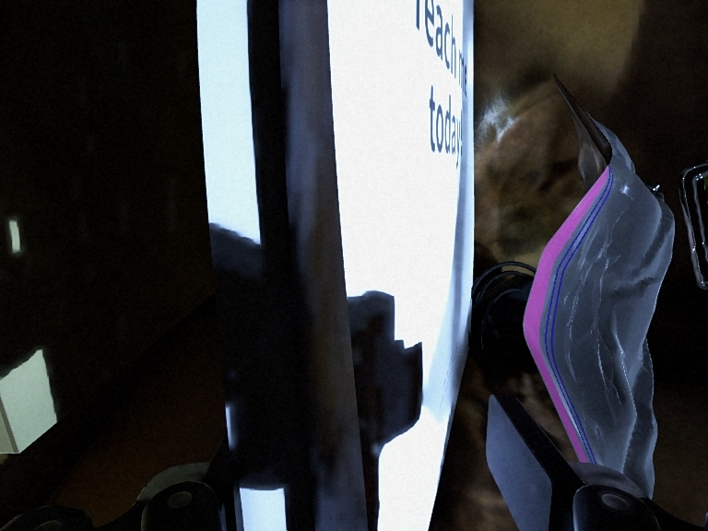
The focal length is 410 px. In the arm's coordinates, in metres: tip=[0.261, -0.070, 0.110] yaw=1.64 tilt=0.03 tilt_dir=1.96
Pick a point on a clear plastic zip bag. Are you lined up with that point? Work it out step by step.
Clear plastic zip bag: at (577, 337)
Spot straight below the gripper: (367, 358)
Error right in the image ≈ 0.095 m
Error up in the image ≈ 0.002 m
Image right, in the arm's axes = (cos(yaw), sin(yaw)) = (cos(1.64), sin(1.64)) = (-0.069, 0.998)
Image up, in the arm's axes = (-sin(yaw), cos(yaw)) = (-0.998, -0.069)
Move = error right × image right + error up × image up = 0.095 × (-0.069, 0.998) + 0.002 × (-0.998, -0.069) = (-0.009, 0.095) m
Target = tip + move = (0.261, -0.070) + (-0.009, 0.095) = (0.252, 0.025) m
Length of the move = √((-0.009)² + 0.095²) = 0.095 m
Lined up (within 0.02 m)? 0.095 ≥ 0.02, so no
